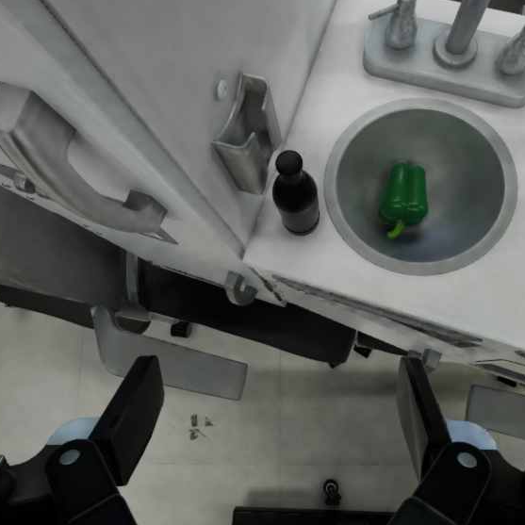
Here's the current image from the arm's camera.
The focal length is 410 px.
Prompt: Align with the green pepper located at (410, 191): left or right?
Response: right

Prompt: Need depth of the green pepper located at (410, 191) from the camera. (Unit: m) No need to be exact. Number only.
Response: 0.38

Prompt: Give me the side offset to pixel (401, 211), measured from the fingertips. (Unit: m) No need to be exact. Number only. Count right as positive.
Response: +0.10

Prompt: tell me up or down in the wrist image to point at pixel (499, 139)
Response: up

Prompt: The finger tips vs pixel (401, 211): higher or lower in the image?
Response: lower

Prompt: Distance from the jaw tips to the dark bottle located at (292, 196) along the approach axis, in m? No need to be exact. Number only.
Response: 0.14

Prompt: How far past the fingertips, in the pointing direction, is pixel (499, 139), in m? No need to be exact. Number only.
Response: 0.24

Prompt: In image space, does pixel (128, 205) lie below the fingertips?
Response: no

